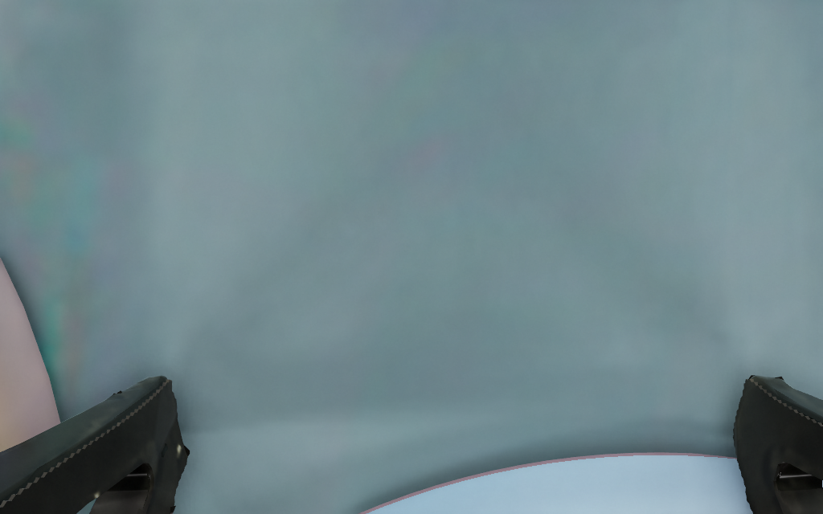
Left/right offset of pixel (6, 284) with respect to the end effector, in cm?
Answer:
left: 7.3 centimeters
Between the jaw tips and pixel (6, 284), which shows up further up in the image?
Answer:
pixel (6, 284)
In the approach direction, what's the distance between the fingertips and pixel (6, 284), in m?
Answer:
approximately 0.007 meters
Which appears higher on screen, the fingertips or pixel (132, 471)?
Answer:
the fingertips
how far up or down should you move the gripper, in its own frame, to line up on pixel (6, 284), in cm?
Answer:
up: 1.9 centimeters
